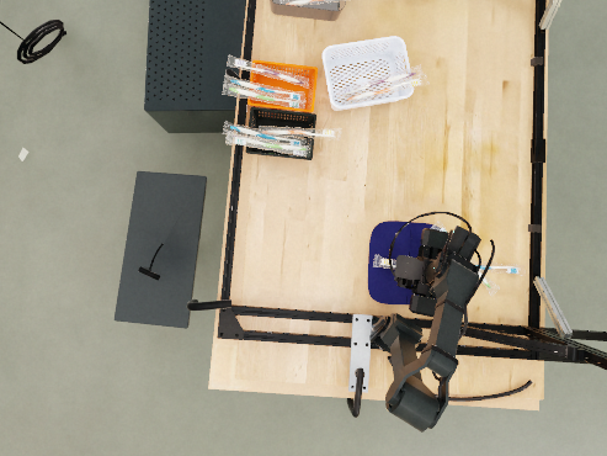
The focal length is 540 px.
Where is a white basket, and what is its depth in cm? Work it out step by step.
Pixel: (393, 42)
Opposite edges: (326, 79), (409, 66)
Span in pixels = sqrt((409 - 326)**2 + (79 - 66)**2) = 84 px
Real span ~ 20.6 cm
Depth = focal length * real span / span in pixels = 540 * 20.6 / 84 = 132.4 cm
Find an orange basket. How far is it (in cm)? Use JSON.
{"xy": [275, 83], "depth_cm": 134.2}
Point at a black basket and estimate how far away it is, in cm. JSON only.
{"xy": [312, 118], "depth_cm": 129.9}
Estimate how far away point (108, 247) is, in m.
2.007
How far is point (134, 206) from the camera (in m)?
1.643
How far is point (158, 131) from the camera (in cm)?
206.8
